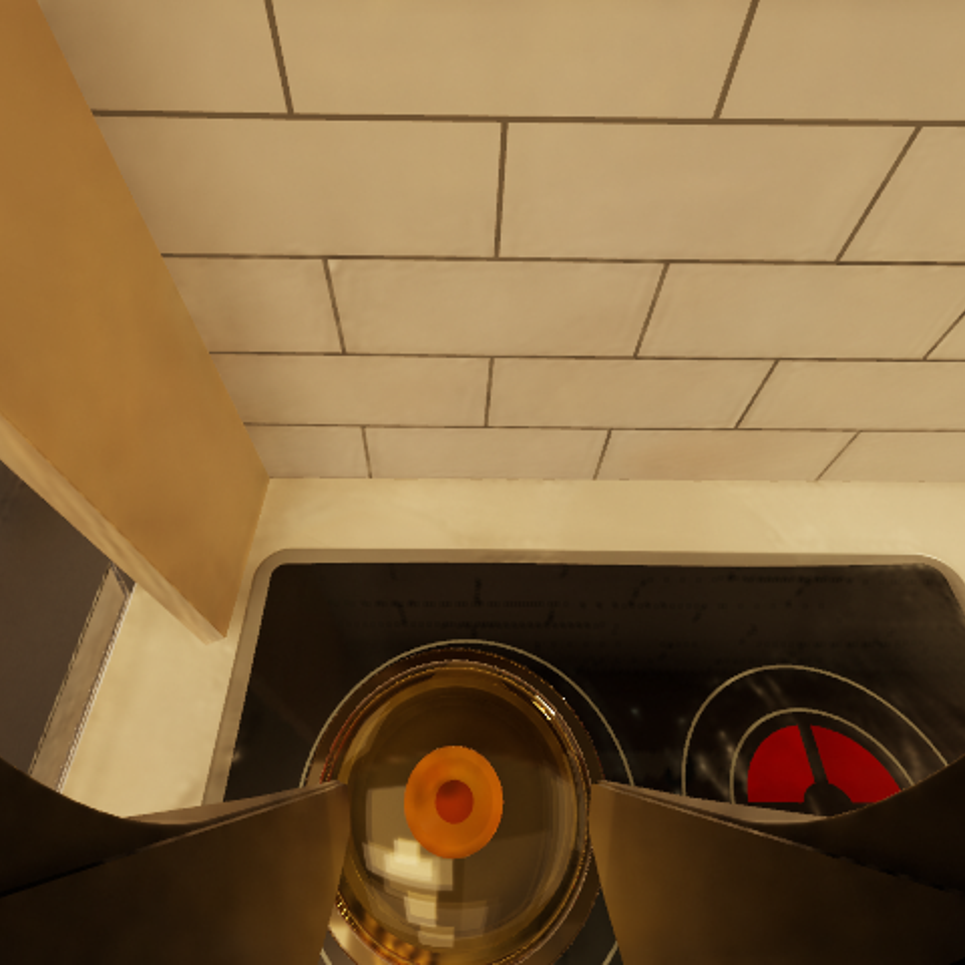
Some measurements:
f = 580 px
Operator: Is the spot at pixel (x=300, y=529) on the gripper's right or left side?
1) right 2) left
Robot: 2
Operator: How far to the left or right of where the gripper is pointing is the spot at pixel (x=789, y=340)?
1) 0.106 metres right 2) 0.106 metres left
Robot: 1
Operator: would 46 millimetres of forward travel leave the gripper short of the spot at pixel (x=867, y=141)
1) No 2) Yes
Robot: 2
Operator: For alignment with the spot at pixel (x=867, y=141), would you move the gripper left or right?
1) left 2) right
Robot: 2
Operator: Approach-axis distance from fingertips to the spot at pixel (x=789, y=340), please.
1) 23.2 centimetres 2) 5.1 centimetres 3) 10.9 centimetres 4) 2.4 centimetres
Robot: 3
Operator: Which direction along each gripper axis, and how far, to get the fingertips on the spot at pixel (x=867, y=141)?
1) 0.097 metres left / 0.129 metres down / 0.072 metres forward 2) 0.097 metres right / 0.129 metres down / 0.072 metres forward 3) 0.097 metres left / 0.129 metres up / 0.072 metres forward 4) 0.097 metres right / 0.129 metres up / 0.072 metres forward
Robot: 4
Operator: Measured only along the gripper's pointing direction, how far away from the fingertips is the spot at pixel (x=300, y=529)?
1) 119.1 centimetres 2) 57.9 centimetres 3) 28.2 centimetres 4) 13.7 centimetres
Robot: 4
